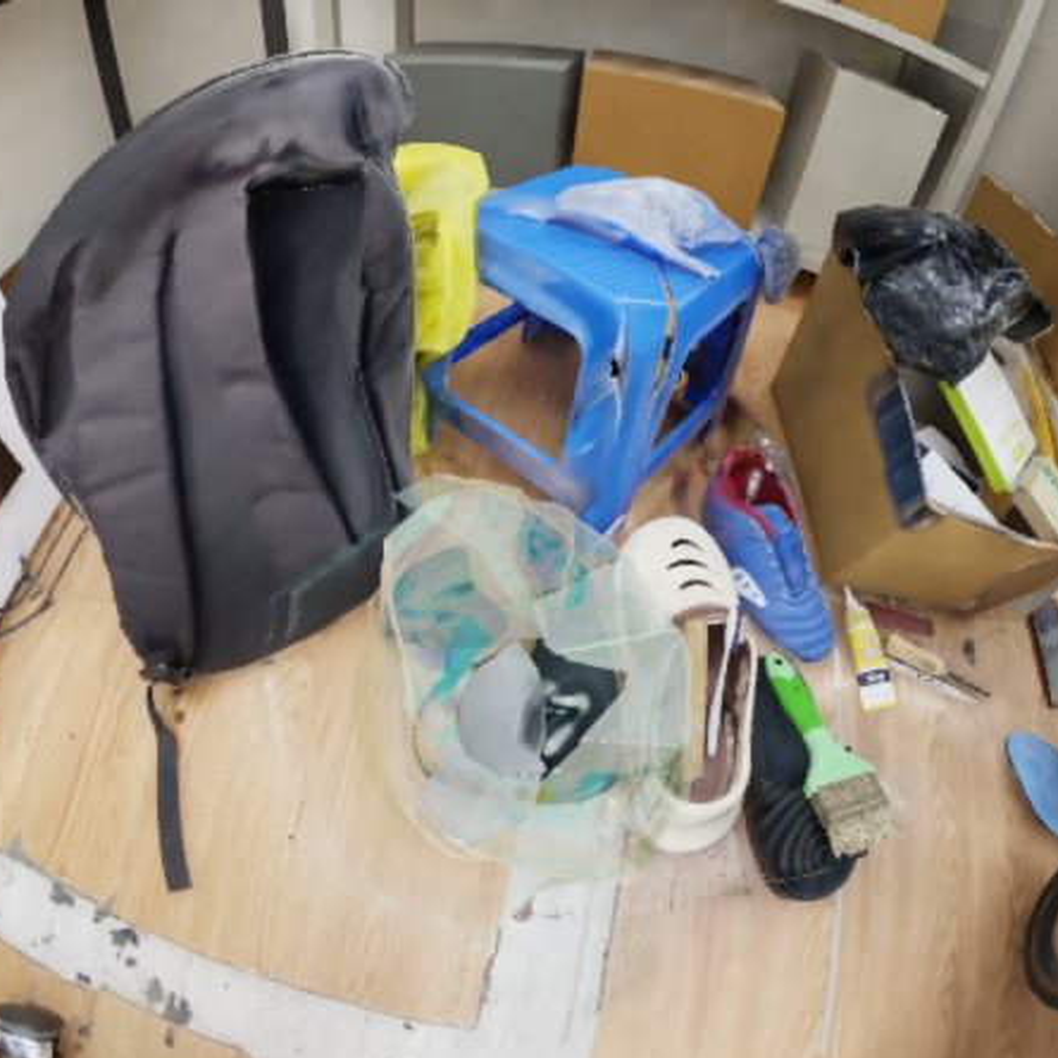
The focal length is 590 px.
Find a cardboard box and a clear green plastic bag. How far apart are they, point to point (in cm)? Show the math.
Cardboard box: at (951, 565), depth ≈ 47.9 cm
Clear green plastic bag: at (456, 618), depth ≈ 44.2 cm
Gap in the image plane ≈ 46.7 cm
Depth gap = 47.9 - 44.2 = 3.7 cm
Straight-line distance = √(gap in the image plane² + depth gap²) = √(46.7² + 3.7²) = 46.8 cm
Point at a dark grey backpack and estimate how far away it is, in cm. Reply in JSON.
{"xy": [210, 318], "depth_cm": 30.0}
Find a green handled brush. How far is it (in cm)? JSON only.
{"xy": [839, 780], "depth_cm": 40.1}
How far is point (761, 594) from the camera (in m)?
0.548
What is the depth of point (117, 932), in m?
0.371
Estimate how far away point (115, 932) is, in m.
0.371
